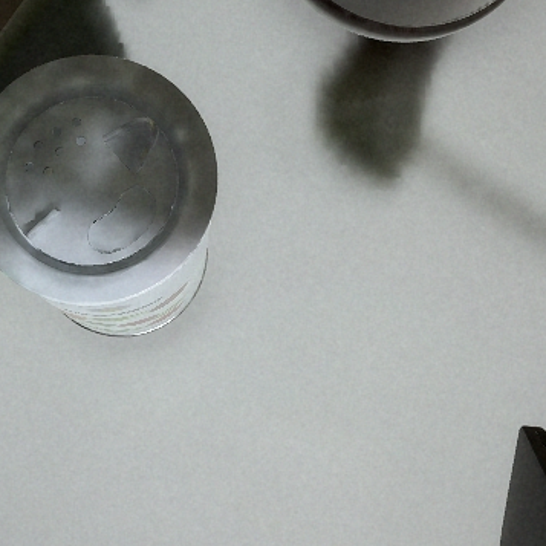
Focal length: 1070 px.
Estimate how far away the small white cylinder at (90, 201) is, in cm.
17.0
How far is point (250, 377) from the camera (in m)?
0.256
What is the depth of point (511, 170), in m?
0.265
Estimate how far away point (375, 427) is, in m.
0.254
